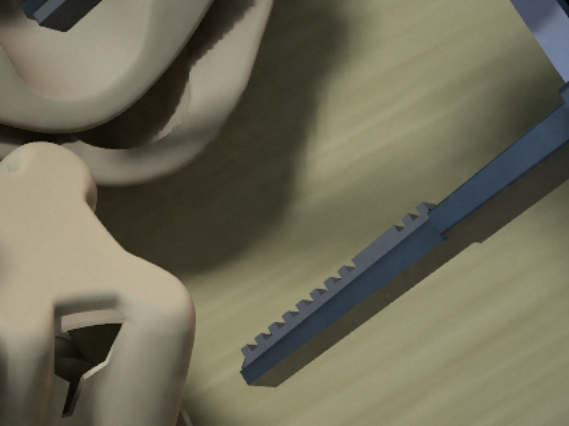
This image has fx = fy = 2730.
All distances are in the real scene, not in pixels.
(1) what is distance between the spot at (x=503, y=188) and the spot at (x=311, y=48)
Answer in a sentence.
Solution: A straight line from the spot at (x=503, y=188) to the spot at (x=311, y=48) would be 8.0 inches long.
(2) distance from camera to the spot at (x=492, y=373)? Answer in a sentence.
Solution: The spot at (x=492, y=373) appears at a camera distance of 28.5 inches.
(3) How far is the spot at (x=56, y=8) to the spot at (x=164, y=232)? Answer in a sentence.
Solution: The vector from the spot at (x=56, y=8) to the spot at (x=164, y=232) has a length of 4.7 inches.
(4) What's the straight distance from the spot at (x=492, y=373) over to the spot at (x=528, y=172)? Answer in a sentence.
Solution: In the real scene, the spot at (x=492, y=373) and the spot at (x=528, y=172) are separated by 7.2 inches, point to point.
